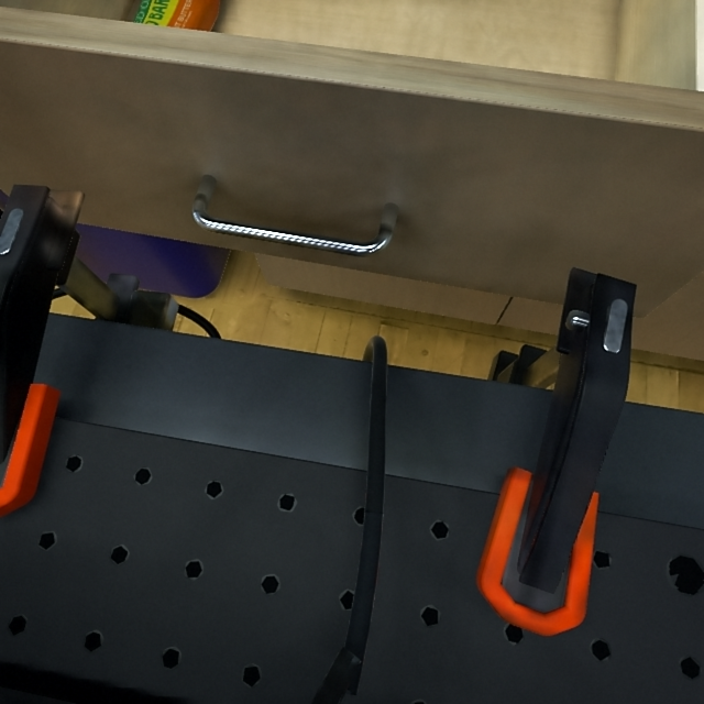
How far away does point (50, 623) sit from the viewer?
16.1 centimetres

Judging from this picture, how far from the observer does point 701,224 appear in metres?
0.232

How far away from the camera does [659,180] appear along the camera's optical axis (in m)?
0.213

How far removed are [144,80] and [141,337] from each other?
0.370ft

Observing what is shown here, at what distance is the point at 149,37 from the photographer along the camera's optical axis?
0.213 metres

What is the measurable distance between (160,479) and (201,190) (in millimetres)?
163

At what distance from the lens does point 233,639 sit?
15.7 centimetres

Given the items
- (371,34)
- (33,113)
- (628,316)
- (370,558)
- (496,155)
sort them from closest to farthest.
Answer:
(370,558), (628,316), (496,155), (33,113), (371,34)

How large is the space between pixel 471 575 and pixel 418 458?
0.043 meters

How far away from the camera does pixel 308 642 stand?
15.6 centimetres

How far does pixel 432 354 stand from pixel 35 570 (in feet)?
2.916

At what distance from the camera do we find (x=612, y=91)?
0.633 ft

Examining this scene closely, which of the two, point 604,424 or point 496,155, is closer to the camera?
point 604,424

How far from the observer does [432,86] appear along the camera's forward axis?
19.8 centimetres

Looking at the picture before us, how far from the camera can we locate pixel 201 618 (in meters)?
0.159

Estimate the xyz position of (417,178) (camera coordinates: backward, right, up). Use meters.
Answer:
(-0.243, 0.031, 0.083)

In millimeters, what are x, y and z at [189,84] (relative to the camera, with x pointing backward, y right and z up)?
(-217, -69, 114)

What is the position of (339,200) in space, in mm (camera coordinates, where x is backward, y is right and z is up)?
(-273, -7, 81)

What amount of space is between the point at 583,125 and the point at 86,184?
0.911 feet

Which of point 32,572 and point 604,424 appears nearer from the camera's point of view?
point 604,424

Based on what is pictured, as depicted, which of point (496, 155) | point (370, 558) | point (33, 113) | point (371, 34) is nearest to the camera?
point (370, 558)

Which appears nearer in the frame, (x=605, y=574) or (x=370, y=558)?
(x=370, y=558)

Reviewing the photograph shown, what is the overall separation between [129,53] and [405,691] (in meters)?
0.255
